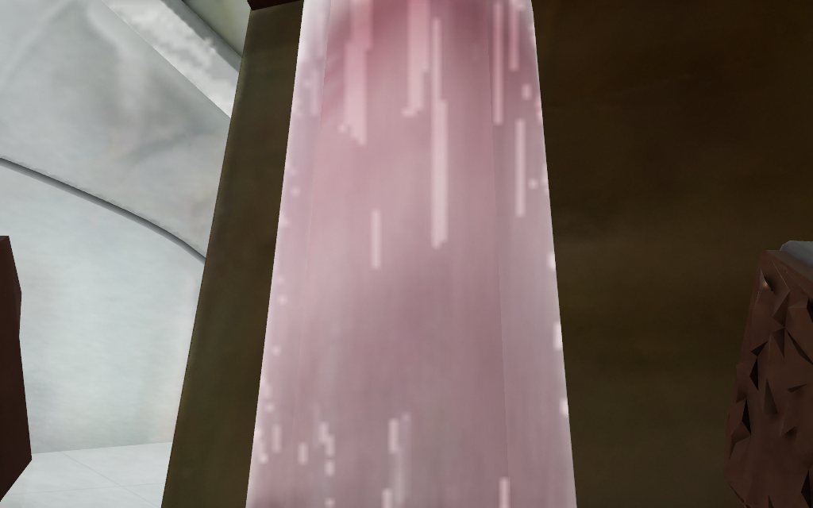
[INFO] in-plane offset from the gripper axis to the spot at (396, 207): 0.1 cm right, then 1.0 cm up
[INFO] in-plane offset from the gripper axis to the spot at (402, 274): 0.2 cm right, then 0.4 cm up
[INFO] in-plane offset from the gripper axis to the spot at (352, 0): 0.5 cm left, then 3.4 cm up
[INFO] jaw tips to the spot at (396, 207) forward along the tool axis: 2.2 cm
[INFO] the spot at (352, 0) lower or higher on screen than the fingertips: higher
